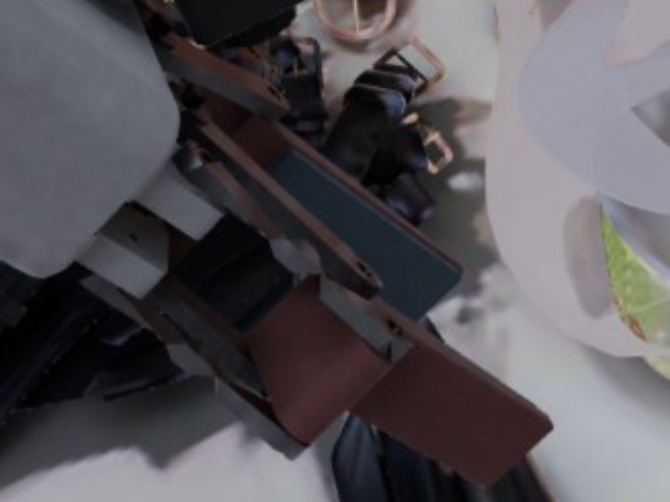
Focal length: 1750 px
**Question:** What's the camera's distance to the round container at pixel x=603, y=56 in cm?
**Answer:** about 63.6 cm

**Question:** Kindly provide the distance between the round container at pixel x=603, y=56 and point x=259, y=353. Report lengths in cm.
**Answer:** about 33.4 cm

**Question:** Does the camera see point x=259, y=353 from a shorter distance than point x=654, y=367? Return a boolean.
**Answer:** true

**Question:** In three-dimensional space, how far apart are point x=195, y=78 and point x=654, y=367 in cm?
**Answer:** about 35.2 cm

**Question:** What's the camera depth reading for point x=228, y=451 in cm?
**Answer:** about 66.3 cm

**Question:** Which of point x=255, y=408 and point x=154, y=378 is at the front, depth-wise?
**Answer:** point x=255, y=408

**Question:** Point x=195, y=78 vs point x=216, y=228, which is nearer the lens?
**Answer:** point x=195, y=78

